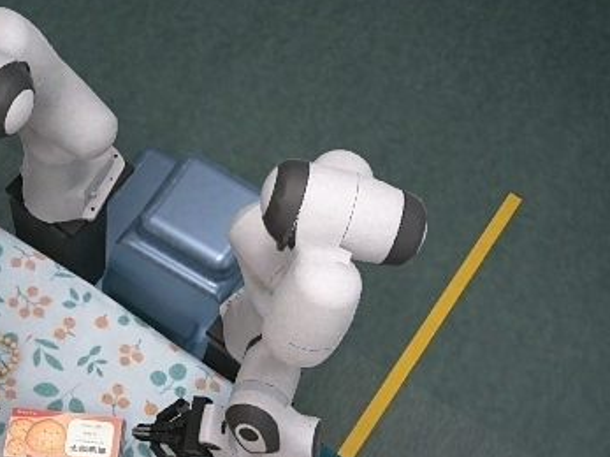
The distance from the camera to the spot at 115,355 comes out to 6 ft.
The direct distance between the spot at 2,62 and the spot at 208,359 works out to 3 ft.
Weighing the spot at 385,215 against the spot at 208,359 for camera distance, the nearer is the spot at 385,215.
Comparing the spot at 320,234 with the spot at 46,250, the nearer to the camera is the spot at 320,234.
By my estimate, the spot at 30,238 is 6 ft from the camera.
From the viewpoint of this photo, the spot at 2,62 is 4 ft away.
